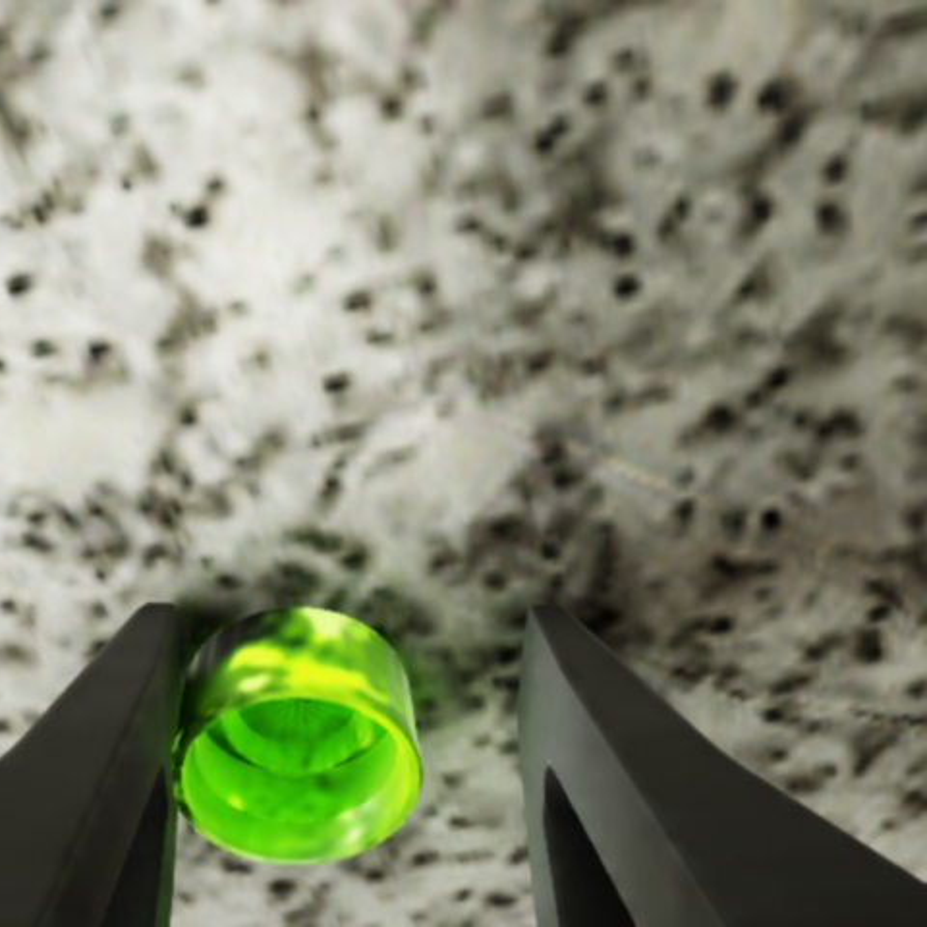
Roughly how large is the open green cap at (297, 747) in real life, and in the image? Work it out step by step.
True size: about 2.4 cm
Opposite edges: (297, 608), (297, 864)
Apparent size = 864 - 608 = 256 px
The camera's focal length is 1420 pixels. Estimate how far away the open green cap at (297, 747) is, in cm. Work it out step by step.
Distance = focal length * true size / apparent size = 1420 * 2.4 / 256 = 13.3 cm
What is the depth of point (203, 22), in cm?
10.0
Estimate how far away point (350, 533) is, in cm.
12.5
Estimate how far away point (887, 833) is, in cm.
14.6
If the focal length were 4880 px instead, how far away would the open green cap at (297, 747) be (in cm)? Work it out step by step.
Distance = focal length * true size / apparent size = 4880 * 2.4 / 256 = 45.8 cm
